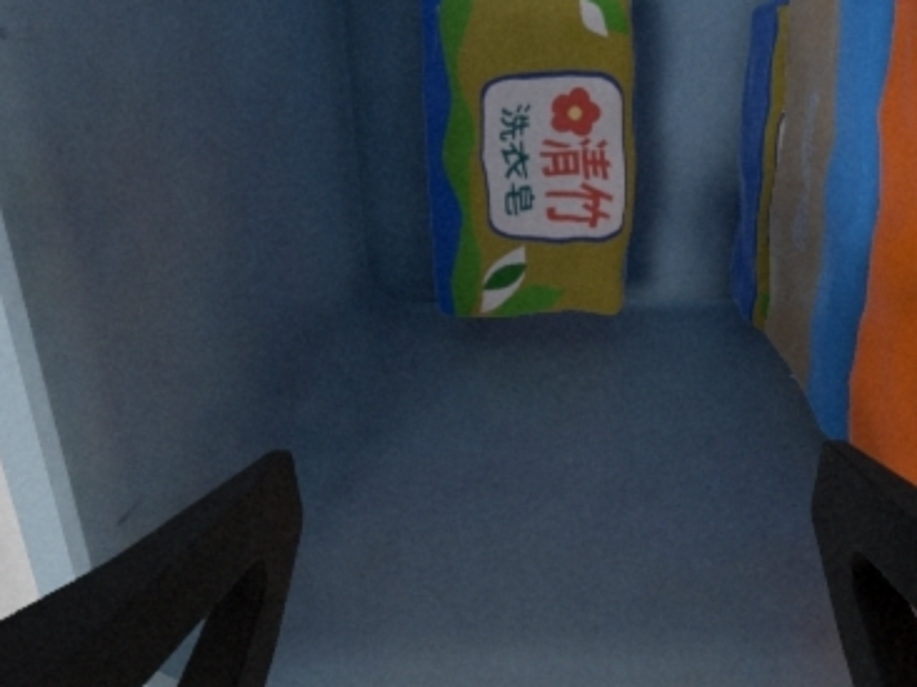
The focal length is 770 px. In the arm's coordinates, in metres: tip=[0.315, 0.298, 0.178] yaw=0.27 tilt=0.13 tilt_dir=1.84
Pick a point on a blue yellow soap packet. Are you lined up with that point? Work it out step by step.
Blue yellow soap packet: pixel (493, 116)
Where the gripper would land: (553, 204)
Gap right in the image ≈ -0.018 m
Gap up in the image ≈ 0.029 m
Image right, in the arm's axes = (cos(yaw), sin(yaw)) = (cos(0.27), sin(0.27)) = (0.964, 0.267)
Image up, in the arm's axes = (-sin(yaw), cos(yaw)) = (-0.267, 0.964)
Move = gap right × image right + gap up × image up = -0.018 × (0.964, 0.267) + 0.029 × (-0.267, 0.964) = (-0.025, 0.023) m
Goal = tip + move = (0.315, 0.298) + (-0.025, 0.023) = (0.290, 0.321) m
Length of the move = √((-0.025)² + 0.023²) = 0.034 m
Lined up (within 0.02 m)? 0.034 ≥ 0.02, so no
